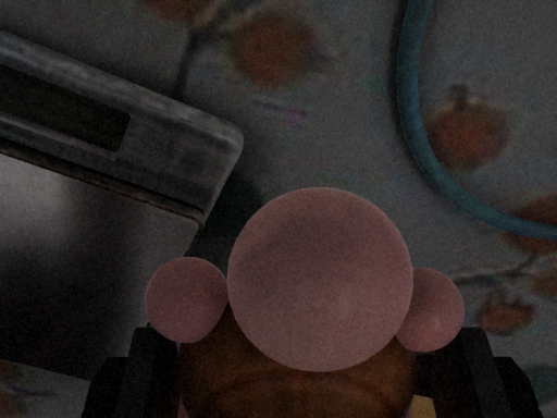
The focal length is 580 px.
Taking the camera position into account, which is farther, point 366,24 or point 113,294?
point 113,294

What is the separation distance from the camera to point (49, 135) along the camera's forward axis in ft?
0.512

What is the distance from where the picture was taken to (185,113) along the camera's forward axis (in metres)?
0.155

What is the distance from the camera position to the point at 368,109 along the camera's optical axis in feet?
0.530

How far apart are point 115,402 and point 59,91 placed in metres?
0.082

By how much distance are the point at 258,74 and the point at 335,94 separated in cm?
2.2

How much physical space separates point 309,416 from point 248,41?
9.3cm

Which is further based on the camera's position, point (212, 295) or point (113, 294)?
point (113, 294)

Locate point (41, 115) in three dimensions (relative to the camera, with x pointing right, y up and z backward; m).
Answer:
(-0.062, 0.024, -0.153)

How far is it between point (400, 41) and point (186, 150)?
0.063 metres

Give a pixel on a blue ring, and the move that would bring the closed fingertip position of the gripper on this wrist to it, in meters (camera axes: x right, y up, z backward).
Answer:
(404, 66), offset (0.026, 0.068, -0.029)

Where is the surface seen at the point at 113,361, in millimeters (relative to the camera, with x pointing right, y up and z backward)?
(-31, -29, -111)

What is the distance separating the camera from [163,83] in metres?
0.157

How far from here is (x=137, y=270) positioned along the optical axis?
18.2 centimetres

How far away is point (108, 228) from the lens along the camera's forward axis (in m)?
0.170

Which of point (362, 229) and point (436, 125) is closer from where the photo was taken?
point (362, 229)

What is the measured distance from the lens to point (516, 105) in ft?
0.526

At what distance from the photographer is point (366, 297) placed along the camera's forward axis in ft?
0.267
